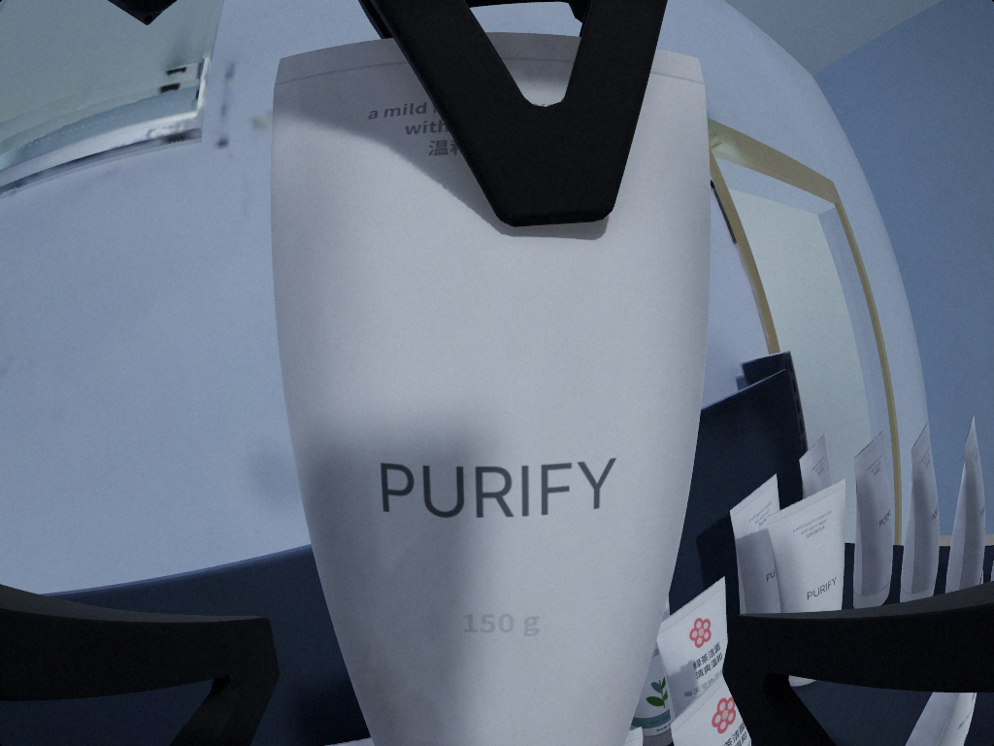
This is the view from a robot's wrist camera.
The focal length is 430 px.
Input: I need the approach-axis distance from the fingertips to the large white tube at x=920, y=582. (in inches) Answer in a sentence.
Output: Looking down the gripper's axis, the fingertips are behind the large white tube at x=920, y=582 by 6.1 in.
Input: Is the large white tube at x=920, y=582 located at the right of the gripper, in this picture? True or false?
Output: true
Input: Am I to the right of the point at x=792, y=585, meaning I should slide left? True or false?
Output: false
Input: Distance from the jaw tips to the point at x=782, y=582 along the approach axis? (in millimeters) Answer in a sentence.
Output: The approach-axis offset between the TCP and the point at x=782, y=582 is 174 mm.
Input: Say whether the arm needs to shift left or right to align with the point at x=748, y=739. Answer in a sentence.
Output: From the hand's current position, the point at x=748, y=739 is to the right.
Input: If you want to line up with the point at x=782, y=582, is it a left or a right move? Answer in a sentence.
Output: Relative to the gripper, the point at x=782, y=582 is on the right.
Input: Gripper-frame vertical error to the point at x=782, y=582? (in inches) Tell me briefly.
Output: The gripper should go 3.1 in down.
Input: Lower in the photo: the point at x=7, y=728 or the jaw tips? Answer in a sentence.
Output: The point at x=7, y=728 is lower in the photo.
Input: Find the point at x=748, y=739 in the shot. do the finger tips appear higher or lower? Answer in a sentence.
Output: In the shot, the finger tips appear higher than the point at x=748, y=739.
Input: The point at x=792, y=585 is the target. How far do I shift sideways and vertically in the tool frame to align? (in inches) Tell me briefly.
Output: The gripper should go 8.2 in right and 3.2 in down.
